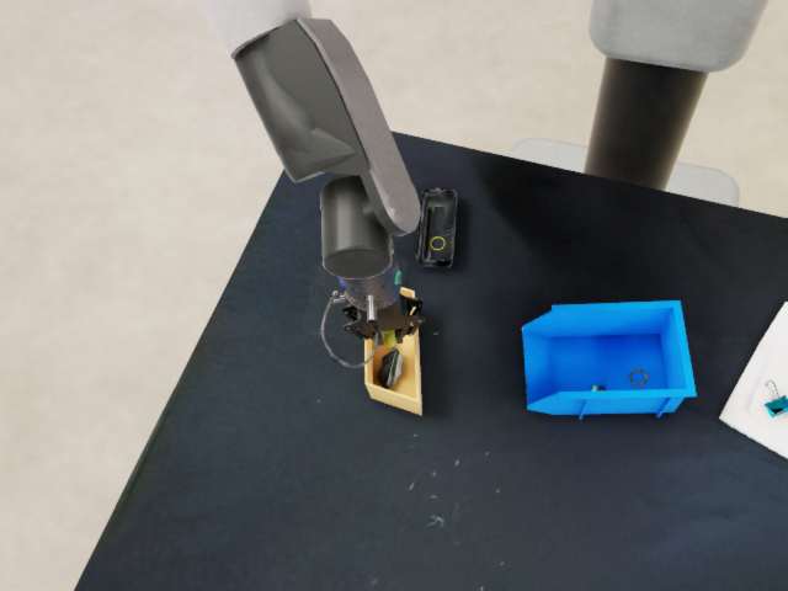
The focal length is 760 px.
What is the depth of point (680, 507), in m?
0.827
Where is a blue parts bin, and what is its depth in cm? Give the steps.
Position in the image: (585, 336)
Edges: (524, 364), (689, 357)
Span in the image = √((689 − 524)² + (364 − 357)²) = 165 px
True span ≈ 18.2 cm
Depth = focal length × true span / span in the image = 760 × 18.2 / 165 = 83.8 cm
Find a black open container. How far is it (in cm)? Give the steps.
Position in the image: (438, 205)
Edges: (418, 226), (455, 229)
Span in the image = √((455 − 418)² + (229 − 226)²) = 37 px
True span ≈ 4.9 cm
Depth = focal length × true span / span in the image = 760 × 4.9 / 37 = 100.6 cm
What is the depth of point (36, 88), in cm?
222.2
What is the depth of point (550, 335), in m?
0.922
